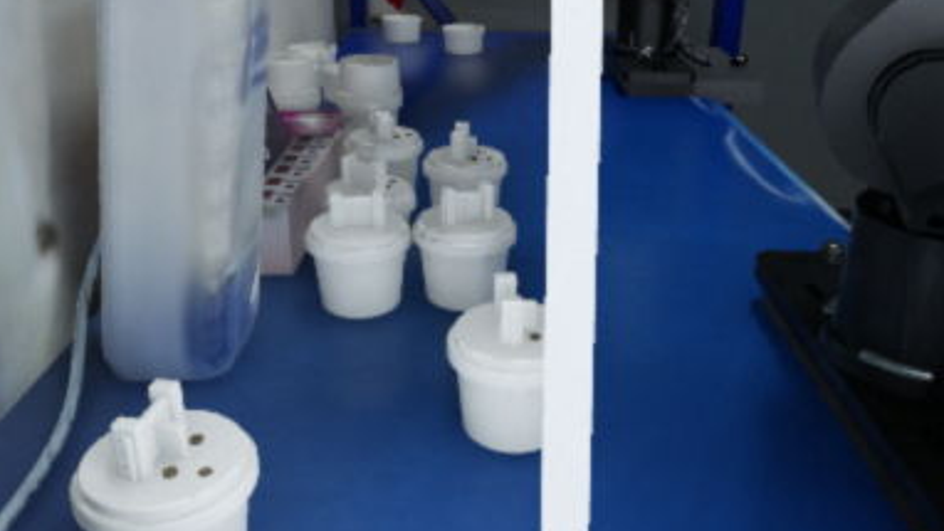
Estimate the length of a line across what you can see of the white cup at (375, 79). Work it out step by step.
True span ≈ 4.6 cm
Endpoints: (338, 79), (400, 79)
Span in the image = 400 - 338 = 62 px
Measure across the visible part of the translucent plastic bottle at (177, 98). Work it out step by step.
True span ≈ 6.4 cm
Endpoints: (99, 98), (266, 98)
Span in the image = 266 - 99 = 167 px
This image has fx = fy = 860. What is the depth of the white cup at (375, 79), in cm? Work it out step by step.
Depth = focal length · true span / span in the image = 860 · 4.6 / 62 = 63.8 cm
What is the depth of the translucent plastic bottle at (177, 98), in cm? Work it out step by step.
Depth = focal length · true span / span in the image = 860 · 6.4 / 167 = 33.0 cm
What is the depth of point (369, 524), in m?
0.274
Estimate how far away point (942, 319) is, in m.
0.288
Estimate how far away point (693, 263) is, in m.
0.465
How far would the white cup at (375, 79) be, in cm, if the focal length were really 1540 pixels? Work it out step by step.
Depth = focal length · true span / span in the image = 1540 · 4.6 / 62 = 114.3 cm
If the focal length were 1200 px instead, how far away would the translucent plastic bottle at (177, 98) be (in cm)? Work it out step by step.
Depth = focal length · true span / span in the image = 1200 · 6.4 / 167 = 46.0 cm
